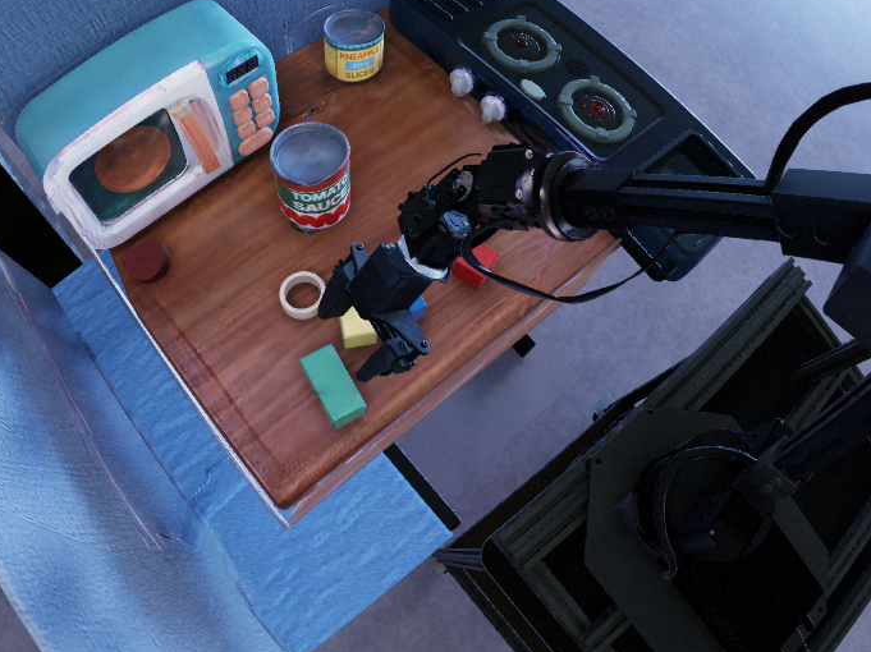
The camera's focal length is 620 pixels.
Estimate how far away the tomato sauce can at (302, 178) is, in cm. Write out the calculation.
Actual span ≈ 6.5 cm
Opposite edges: (276, 185), (349, 168)
Span in pixels = √((349 - 276)² + (185 - 168)²) = 75 px
Depth = focal length × actual span / span in pixels = 620 × 6.5 / 75 = 53.7 cm
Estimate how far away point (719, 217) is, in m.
0.240
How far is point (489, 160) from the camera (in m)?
0.321
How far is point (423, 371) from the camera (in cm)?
54.3
